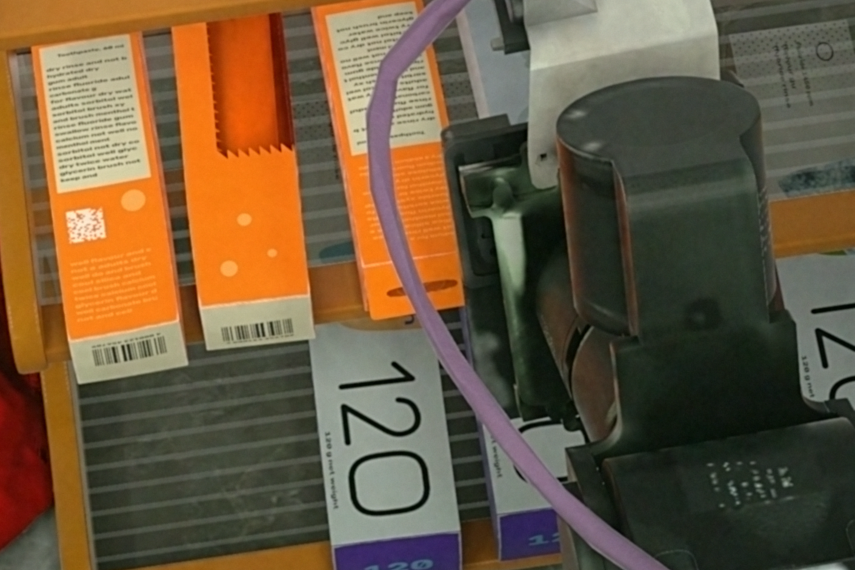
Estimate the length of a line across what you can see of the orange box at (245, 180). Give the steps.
Physical span: about 3.8 cm
Edge pixels: (185, 187), (297, 175)
Span in pixels = sqrt((297 - 185)^2 + (187 - 175)^2) = 113 px
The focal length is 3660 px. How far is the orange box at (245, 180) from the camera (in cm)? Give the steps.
Distance = focal length * physical span / span in pixels = 3660 * 3.8 / 113 = 123.1 cm
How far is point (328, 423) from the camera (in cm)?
132.5
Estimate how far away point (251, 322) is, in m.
1.220
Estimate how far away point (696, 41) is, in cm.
107.1
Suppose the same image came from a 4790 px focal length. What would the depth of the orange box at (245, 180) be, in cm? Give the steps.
Distance = focal length * physical span / span in pixels = 4790 * 3.8 / 113 = 161.1 cm
